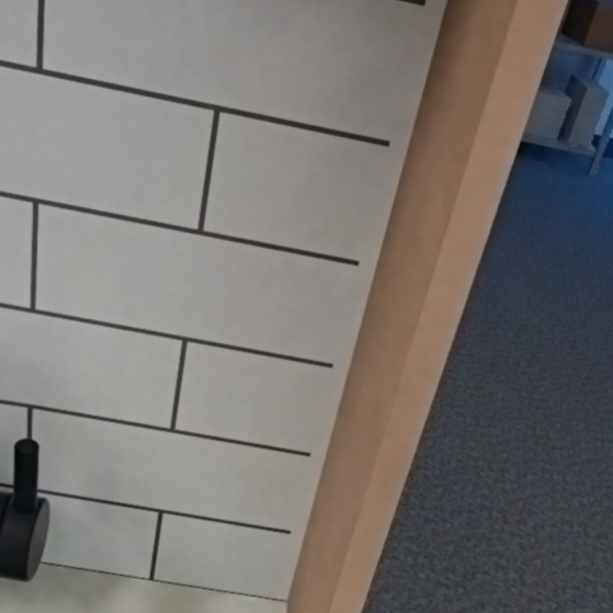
For this image, determine the depth of the tap lever at 32,511. In m, please. Format: JSON

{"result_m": 0.267}

Depth-wise, which is further back, pixel 305,61 or pixel 611,515? Format: JSON

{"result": "pixel 611,515"}

how far away is pixel 206,93 from the camera in this shot
In m, please. Format: JSON

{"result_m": 0.237}

The tap lever at 32,511 and pixel 30,285: distance in m? Format: JSON

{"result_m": 0.074}

Which of these is closer to the viewer: pixel 431,501 or pixel 30,285? Format: JSON

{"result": "pixel 30,285"}

Tell me the distance between pixel 230,318 and pixel 431,501. In m, please. Format: JSON

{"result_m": 1.323}

